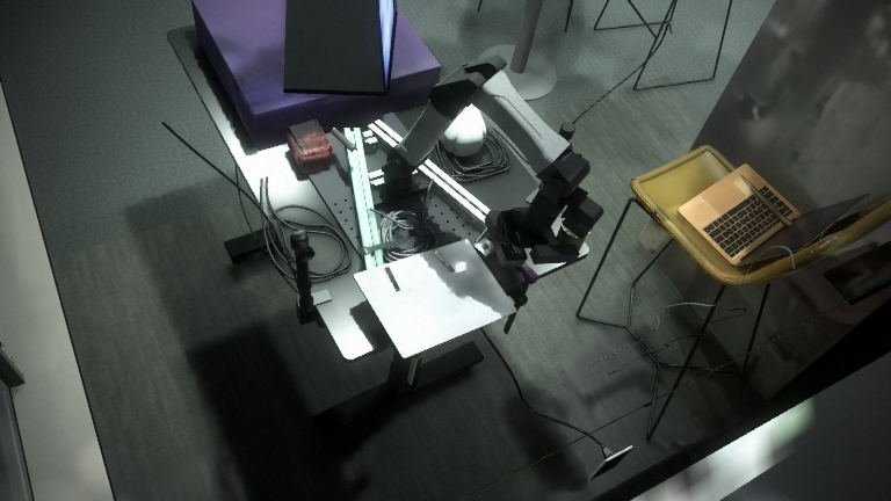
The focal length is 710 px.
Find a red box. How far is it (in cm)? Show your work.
Location: (317, 146)
Edges: (302, 122), (316, 169)
Size in the image = sqrt((316 - 302)^2 + (169 - 122)^2) = 49 px
Real size: about 10.9 cm
Distance = focal length * real size / size in the image = 710 * 10.9 / 49 = 157.9 cm
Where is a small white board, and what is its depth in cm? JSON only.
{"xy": [440, 312], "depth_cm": 141.8}
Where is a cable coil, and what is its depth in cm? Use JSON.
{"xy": [283, 220], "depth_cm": 153.4}
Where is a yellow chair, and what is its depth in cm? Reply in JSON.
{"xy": [703, 167], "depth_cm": 200.2}
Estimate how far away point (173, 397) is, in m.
2.191
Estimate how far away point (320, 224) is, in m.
1.541
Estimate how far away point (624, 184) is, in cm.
295.7
